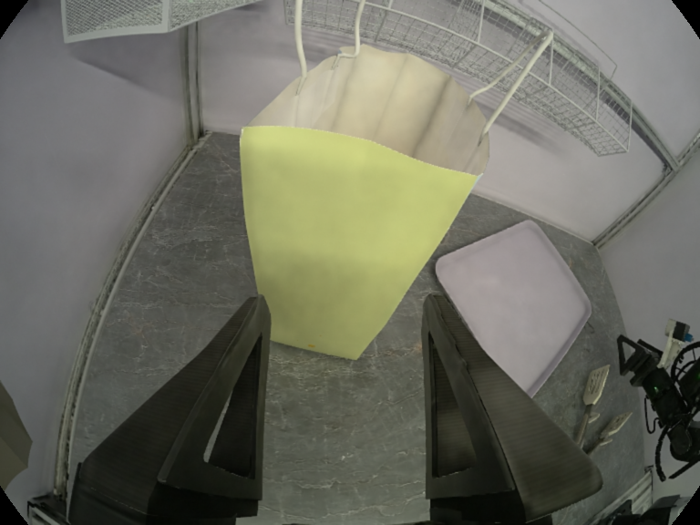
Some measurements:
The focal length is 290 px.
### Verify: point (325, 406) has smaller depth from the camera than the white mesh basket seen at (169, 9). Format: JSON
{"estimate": false}

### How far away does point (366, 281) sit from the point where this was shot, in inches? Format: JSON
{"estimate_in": 7.4}

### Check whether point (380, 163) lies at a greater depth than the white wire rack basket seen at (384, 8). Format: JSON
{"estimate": false}

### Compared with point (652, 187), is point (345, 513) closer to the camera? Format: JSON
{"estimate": true}

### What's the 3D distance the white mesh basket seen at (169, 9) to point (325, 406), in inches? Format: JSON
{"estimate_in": 16.0}

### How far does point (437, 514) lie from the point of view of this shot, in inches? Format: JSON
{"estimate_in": 2.5}

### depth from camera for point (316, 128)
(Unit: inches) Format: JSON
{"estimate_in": 9.2}

